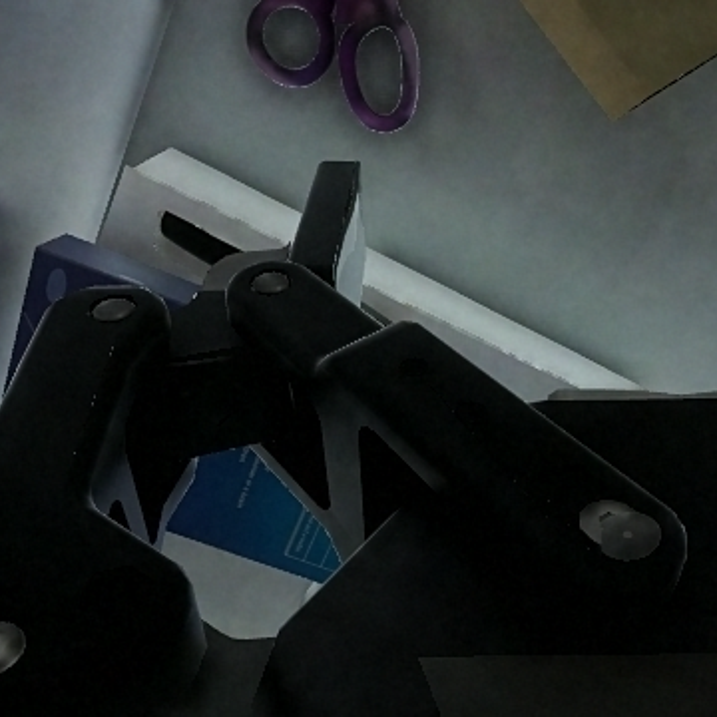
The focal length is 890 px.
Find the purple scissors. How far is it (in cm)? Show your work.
Location: (375, 16)
Endpoints: (256, 66), (418, 66)
Apparent span = 418 − 256 = 162 px
Physical span ≈ 5.3 cm
Distance = focal length × physical span / apparent span = 890 × 5.3 / 162 = 29.1 cm
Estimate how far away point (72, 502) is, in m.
0.081
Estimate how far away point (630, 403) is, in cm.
9.7
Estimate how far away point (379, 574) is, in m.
0.078
